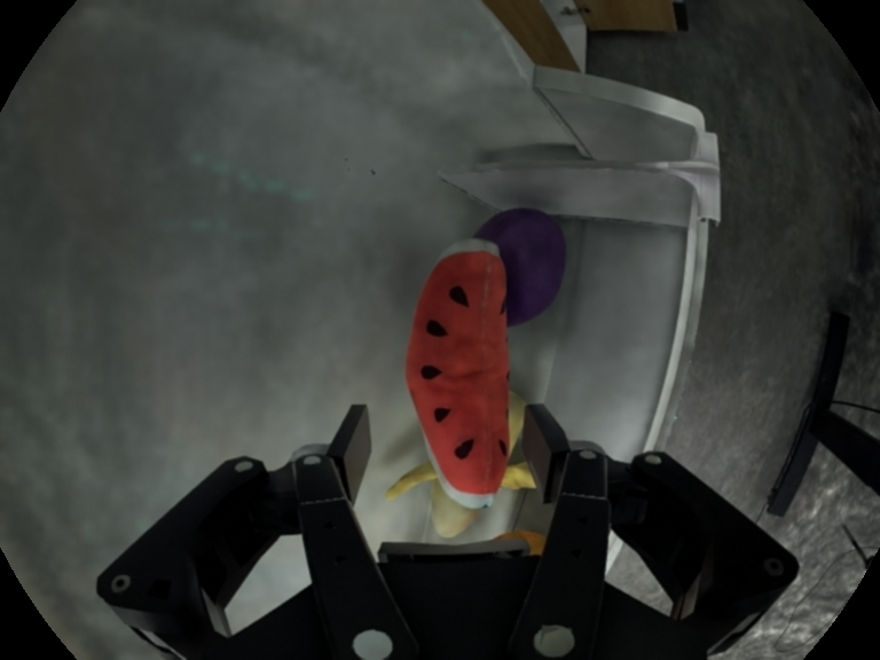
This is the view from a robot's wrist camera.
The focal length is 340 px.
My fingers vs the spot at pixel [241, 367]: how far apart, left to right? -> Around 10.2 cm to the left.
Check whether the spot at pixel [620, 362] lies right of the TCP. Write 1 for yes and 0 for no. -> 1
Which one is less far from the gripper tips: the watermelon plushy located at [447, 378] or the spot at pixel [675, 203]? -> Closest is the watermelon plushy located at [447, 378].
